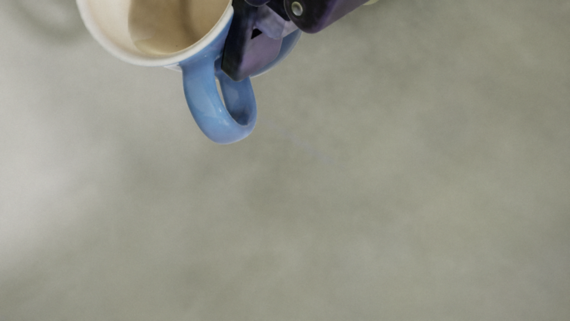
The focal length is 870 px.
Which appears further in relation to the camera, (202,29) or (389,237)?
(389,237)

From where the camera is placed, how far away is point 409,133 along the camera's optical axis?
39.3cm

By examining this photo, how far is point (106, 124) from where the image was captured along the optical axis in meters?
0.389

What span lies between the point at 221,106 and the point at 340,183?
12.4 centimetres

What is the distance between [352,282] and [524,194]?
0.088 metres

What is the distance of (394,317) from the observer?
0.364 meters

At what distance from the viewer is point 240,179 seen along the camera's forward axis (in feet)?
1.254

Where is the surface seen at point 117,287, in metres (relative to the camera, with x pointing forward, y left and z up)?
(0.364, 0.070, -0.053)

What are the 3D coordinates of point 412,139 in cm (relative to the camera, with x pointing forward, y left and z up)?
(39.2, -5.8, 1.0)

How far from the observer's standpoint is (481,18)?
0.415m

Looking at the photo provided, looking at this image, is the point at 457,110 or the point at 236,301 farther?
the point at 457,110

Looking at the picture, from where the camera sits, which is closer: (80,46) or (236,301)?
(236,301)

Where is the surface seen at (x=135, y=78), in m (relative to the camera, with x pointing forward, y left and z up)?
(0.397, 0.068, 0.037)

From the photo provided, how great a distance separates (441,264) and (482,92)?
3.35 inches

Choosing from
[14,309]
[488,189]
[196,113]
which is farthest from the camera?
[488,189]

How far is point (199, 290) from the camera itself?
365 mm

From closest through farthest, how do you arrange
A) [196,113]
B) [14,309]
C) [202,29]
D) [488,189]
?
[196,113] → [202,29] → [14,309] → [488,189]

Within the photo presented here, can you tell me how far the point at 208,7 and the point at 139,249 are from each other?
0.360 ft

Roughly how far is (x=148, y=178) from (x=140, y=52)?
0.370 feet

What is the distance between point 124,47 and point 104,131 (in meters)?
0.116

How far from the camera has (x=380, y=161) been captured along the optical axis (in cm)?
38.8

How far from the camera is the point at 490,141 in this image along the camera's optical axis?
393mm

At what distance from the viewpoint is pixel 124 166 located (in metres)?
0.383
